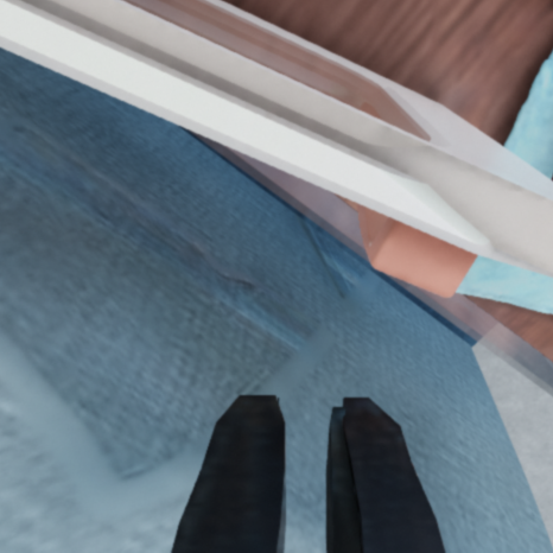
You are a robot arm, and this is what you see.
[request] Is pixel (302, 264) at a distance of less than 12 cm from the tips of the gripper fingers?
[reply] no
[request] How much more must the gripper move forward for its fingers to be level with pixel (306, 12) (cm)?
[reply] 14.6 cm
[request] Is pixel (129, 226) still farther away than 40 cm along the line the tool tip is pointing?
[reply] no
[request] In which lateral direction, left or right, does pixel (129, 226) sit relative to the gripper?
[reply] left
